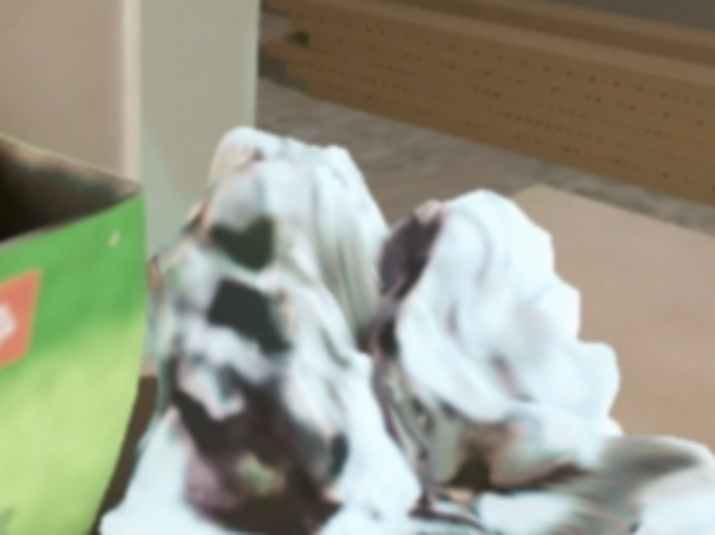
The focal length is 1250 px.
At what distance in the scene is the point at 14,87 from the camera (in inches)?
9.60

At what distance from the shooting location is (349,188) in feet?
0.727

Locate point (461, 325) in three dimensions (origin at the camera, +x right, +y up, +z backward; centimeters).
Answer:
(1.7, -1.0, -22.2)

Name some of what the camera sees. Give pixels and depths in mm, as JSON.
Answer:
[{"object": "crumpled paper", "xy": [406, 486], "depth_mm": 211}]

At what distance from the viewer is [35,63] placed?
0.808ft

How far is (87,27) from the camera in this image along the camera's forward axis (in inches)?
10.00

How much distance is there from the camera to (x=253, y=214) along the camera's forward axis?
20.4 centimetres

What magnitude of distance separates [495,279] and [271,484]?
0.053 m

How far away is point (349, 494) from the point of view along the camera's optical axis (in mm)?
201

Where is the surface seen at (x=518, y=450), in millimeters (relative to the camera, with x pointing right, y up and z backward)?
(26, -30, -212)

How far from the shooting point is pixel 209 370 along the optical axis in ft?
0.667

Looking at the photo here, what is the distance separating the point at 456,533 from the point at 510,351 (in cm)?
3.4

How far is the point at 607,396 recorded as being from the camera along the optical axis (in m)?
0.225
